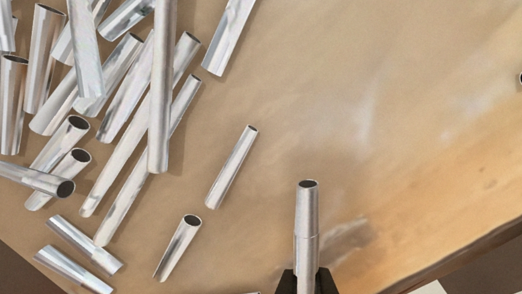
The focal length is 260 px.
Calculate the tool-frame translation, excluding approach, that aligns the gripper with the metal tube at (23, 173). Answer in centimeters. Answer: Shift 11.7 centimeters to the left and 2.9 centimeters up.
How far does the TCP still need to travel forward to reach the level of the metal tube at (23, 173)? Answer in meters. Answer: About 0.025 meters, forward only.
